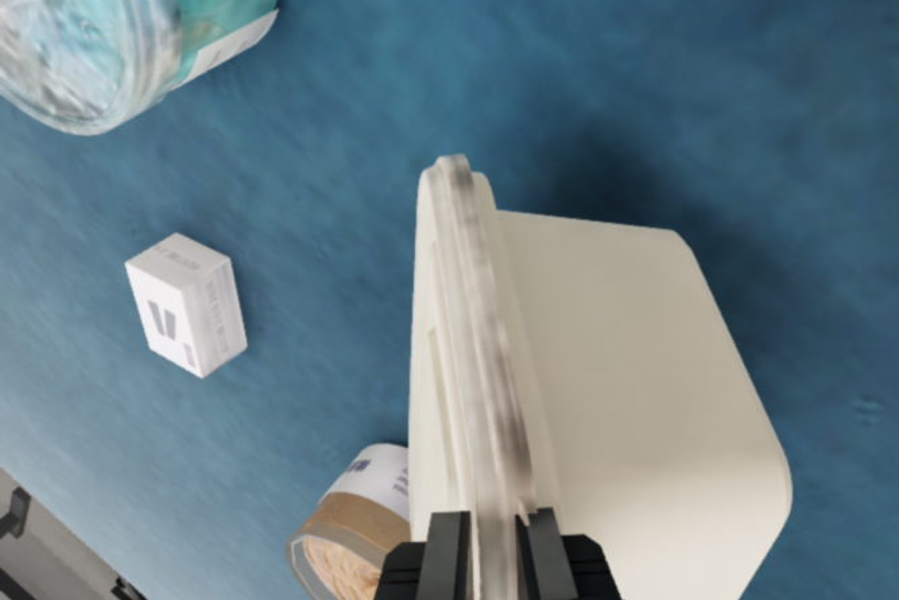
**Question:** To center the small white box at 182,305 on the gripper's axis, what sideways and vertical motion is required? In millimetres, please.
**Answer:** Left by 130 mm; up by 16 mm.

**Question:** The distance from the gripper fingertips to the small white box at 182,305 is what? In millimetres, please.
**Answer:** About 270 mm.

